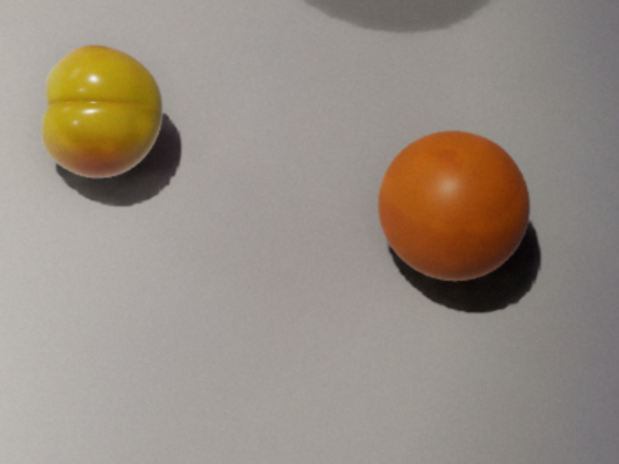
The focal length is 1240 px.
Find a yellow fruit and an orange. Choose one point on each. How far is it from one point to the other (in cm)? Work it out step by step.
Yellow fruit: at (116, 109), depth ≈ 57.0 cm
Orange: at (453, 176), depth ≈ 57.1 cm
Gap in the image plane ≈ 15.8 cm
Depth gap = 57.1 − 57.0 = 0.1 cm
Distance = √(gap in the image plane² + depth gap²) = √(15.8² + 0.1²) = 15.8 cm
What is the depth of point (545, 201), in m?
0.66
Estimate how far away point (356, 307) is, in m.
0.61
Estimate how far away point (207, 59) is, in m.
0.66
